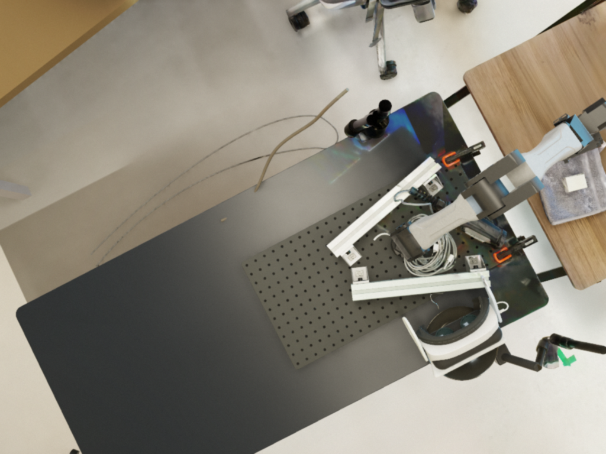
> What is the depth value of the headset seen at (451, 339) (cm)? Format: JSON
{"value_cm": 140}
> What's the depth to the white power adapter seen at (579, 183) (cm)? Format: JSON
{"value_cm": 153}
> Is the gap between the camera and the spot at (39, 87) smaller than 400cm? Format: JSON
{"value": true}
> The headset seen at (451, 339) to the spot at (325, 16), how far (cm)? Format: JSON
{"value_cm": 144}
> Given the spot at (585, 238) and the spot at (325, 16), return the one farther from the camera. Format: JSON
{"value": "spot at (325, 16)"}
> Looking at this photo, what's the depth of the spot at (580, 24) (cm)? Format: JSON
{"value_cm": 160}
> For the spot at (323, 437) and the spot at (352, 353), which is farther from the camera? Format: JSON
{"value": "spot at (323, 437)"}
